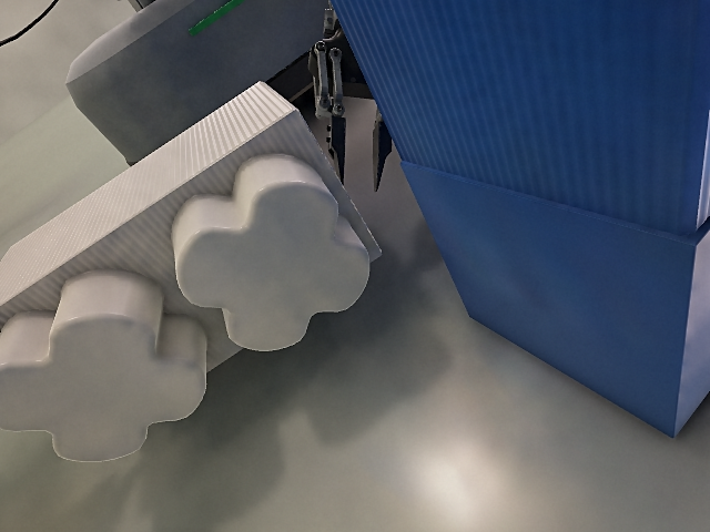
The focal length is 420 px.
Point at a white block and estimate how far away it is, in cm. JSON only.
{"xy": [78, 355], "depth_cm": 26.6}
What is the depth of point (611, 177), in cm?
14.0
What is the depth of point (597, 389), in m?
0.258
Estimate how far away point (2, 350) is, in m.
0.265
